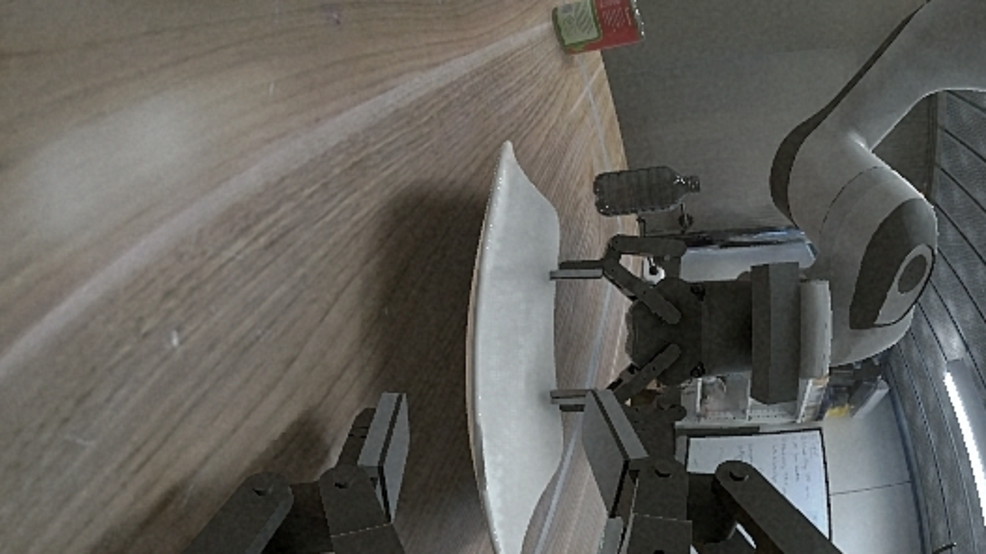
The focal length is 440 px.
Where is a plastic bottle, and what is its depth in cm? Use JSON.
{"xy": [665, 186], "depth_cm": 48.3}
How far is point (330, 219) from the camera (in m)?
0.157
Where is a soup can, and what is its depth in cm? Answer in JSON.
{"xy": [582, 23], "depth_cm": 44.9}
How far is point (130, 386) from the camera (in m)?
0.085
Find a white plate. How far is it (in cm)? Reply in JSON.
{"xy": [528, 244], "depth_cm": 29.4}
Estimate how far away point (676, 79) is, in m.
1.646
